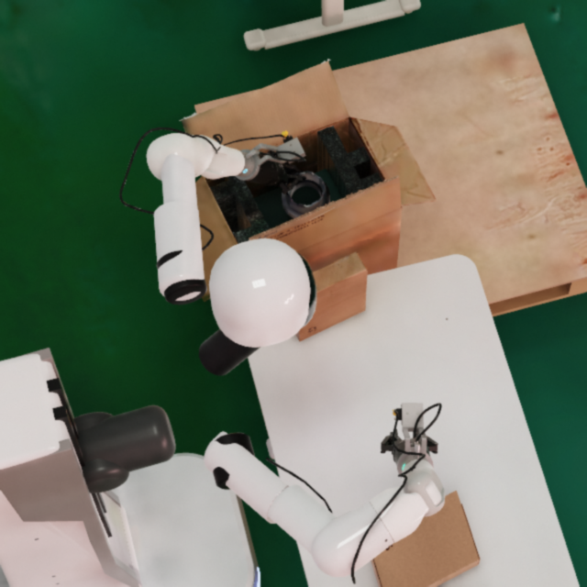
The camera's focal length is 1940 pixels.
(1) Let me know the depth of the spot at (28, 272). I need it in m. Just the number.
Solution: 5.48
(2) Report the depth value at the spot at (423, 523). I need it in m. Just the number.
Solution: 4.40
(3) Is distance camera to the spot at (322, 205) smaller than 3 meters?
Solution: No.
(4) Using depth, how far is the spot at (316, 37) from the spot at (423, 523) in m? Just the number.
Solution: 1.90
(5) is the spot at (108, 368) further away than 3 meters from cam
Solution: Yes.
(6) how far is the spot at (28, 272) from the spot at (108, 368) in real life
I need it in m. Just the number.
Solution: 0.37
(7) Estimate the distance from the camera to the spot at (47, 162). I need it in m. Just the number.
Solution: 5.62
